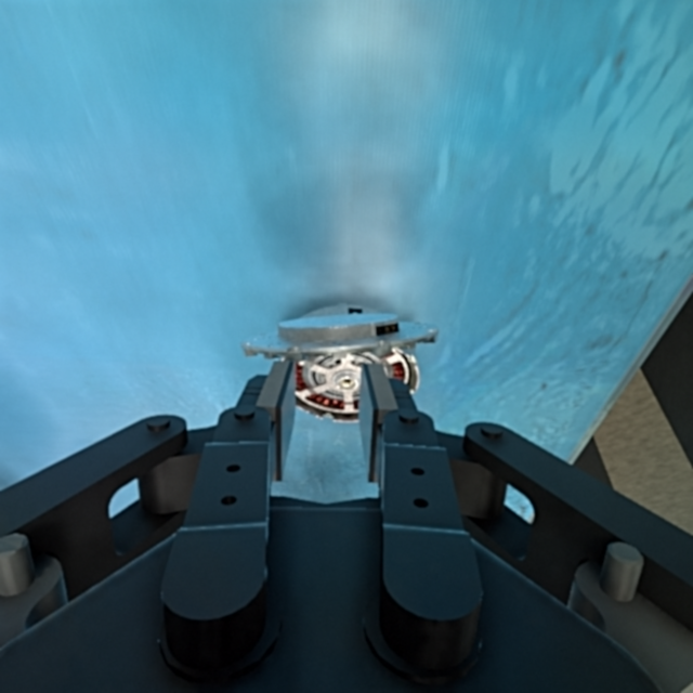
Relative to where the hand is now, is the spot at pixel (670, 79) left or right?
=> Right, as far as I can tell.
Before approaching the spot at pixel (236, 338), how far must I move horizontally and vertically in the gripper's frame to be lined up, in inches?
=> To line the gripper up with the spot at pixel (236, 338) in its own frame, it should move 2.7 inches left and 1.6 inches down.
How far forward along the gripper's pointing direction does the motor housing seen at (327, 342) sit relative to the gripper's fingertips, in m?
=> The motor housing seen at (327, 342) is 0.054 metres ahead.
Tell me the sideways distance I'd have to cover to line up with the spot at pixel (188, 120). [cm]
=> Maybe 6.7 centimetres left.
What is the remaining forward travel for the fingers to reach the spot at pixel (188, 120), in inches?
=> 4.6 inches from the fingertips.
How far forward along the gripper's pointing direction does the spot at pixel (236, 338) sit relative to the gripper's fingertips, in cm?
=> That'd be 19.0 centimetres.
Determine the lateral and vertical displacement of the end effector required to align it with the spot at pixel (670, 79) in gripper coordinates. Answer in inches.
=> To center the spot at pixel (670, 79) on the tool axis, the gripper moves 6.1 inches right and 4.3 inches up.
